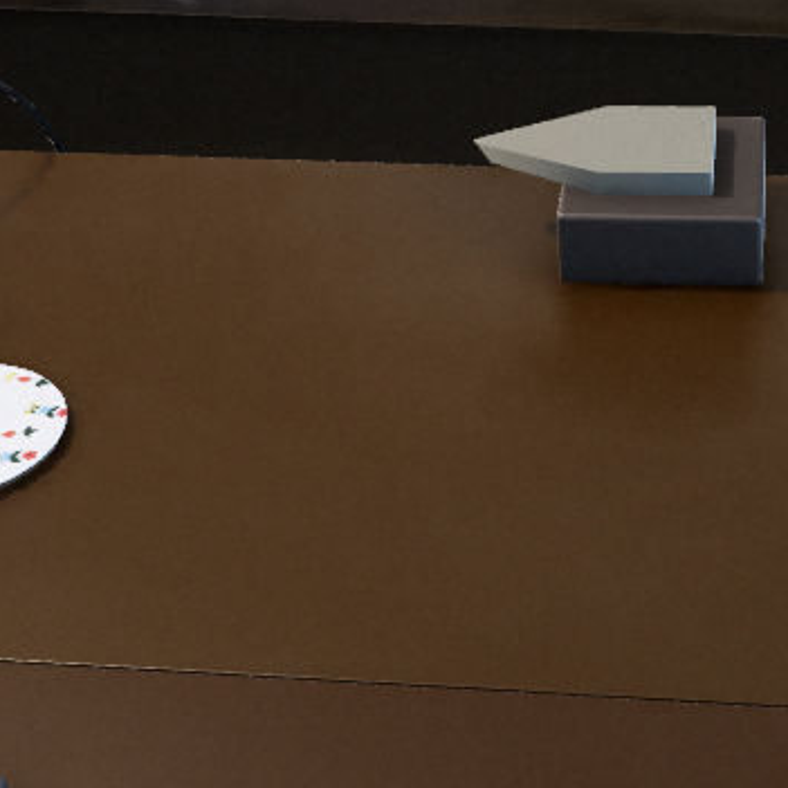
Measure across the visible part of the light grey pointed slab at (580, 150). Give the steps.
True size ≈ 11.6 cm
Edge pixels: (482, 150), (713, 150)
Apparent size = 713 - 482 = 231 px
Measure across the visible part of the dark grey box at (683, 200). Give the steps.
True size ≈ 10.0 cm
Edge pixels: (559, 200), (764, 200)
Apparent size = 764 - 559 = 205 px
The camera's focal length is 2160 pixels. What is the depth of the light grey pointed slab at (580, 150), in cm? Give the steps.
Distance = focal length * true size / apparent size = 2160 * 11.6 / 231 = 108.5 cm
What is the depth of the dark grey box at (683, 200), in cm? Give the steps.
Distance = focal length * true size / apparent size = 2160 * 10.0 / 205 = 105.4 cm
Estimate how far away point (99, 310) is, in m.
1.047
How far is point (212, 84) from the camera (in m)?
1.645
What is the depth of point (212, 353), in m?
1.015
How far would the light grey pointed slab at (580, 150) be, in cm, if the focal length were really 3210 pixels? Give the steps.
Distance = focal length * true size / apparent size = 3210 * 11.6 / 231 = 161.2 cm
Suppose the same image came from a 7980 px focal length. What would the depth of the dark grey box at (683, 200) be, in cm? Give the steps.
Distance = focal length * true size / apparent size = 7980 * 10.0 / 205 = 389.3 cm
